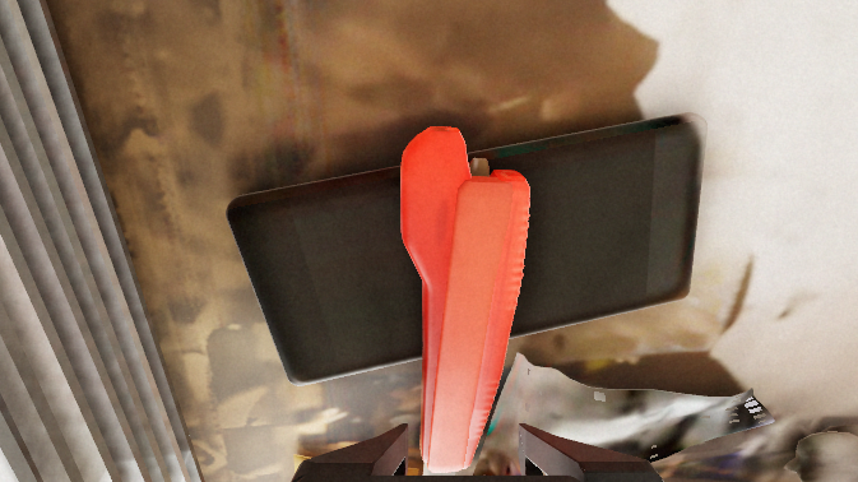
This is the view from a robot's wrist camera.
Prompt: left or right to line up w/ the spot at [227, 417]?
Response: left

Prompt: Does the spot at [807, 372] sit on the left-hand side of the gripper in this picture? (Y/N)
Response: N

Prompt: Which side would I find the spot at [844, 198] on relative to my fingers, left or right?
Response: right

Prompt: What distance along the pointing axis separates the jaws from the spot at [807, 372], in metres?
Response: 0.059 metres

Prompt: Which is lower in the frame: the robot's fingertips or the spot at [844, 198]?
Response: the robot's fingertips

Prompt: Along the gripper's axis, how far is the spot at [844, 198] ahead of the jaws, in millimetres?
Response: 20 millimetres

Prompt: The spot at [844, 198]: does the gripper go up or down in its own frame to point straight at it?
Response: up

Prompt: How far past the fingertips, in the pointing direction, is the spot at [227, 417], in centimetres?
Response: 1.0 centimetres

